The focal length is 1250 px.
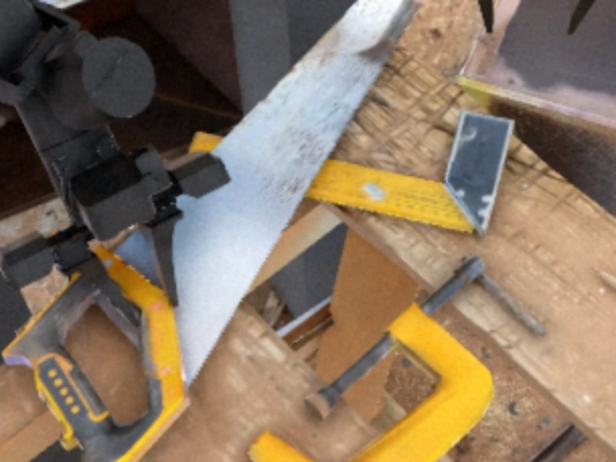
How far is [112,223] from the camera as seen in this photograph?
2.882 feet

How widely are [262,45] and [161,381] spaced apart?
621 millimetres

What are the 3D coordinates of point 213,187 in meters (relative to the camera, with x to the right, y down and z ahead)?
(-0.072, -0.033, 0.949)

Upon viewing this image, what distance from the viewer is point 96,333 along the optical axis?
100.2 cm

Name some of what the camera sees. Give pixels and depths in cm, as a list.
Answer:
- hand saw [177, 345]: 95.9 cm
- yellow clamp [424, 444]: 93.4 cm

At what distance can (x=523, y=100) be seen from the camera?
1.523m

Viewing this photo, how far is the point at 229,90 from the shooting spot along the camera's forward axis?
2136 mm

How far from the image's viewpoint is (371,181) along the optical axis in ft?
3.477

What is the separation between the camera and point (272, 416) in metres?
0.966

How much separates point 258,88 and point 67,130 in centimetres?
66.9

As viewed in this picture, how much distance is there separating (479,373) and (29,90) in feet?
1.304

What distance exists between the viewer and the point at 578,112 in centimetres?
150.1

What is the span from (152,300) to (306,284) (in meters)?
0.882

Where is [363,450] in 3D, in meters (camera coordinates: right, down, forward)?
(0.041, 0.163, 0.933)

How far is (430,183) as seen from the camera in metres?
1.056
